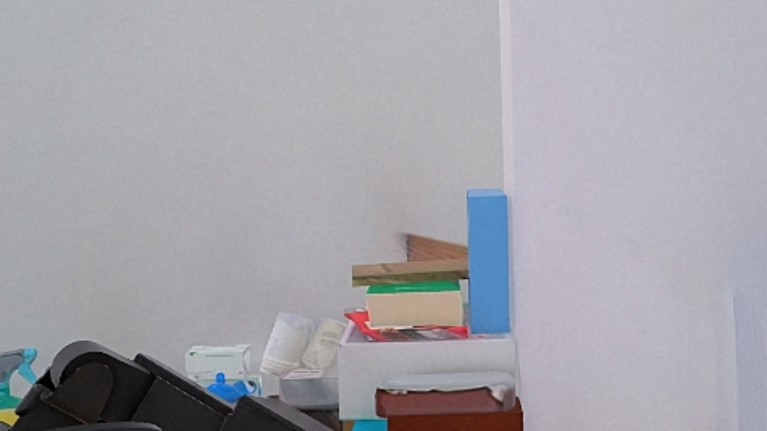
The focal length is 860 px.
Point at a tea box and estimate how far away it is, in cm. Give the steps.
Position in the image: (404, 301)
Endpoints: (368, 308), (461, 302)
Size in pixels = sqrt((461 - 368)^2 + (308 - 302)^2) = 93 px
True size ≈ 12.6 cm
Depth = focal length * true size / size in pixels = 860 * 12.6 / 93 = 116.5 cm
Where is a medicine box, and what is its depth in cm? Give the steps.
Position in the image: (209, 359)
Endpoints: (186, 363), (250, 360)
Size in pixels = sqrt((250 - 186)^2 + (363 - 360)^2) = 64 px
True size ≈ 9.4 cm
Depth = focal length * true size / size in pixels = 860 * 9.4 / 64 = 126.3 cm
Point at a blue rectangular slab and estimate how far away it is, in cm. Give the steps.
Position in the image: (496, 304)
Endpoints: (487, 188), (489, 333)
Size in pixels = sqrt((489 - 487)^2 + (333 - 188)^2) = 145 px
True size ≈ 20.2 cm
Depth = focal length * true size / size in pixels = 860 * 20.2 / 145 = 119.8 cm
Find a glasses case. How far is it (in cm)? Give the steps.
Position in the image: (477, 397)
Endpoints: (374, 397), (514, 390)
Size in pixels = sqrt((514 - 374)^2 + (397 - 390)^2) = 140 px
True size ≈ 17.4 cm
Depth = focal length * true size / size in pixels = 860 * 17.4 / 140 = 106.9 cm
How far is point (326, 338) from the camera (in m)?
1.308
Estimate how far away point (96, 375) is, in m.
0.842
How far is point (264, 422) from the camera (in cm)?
79.8
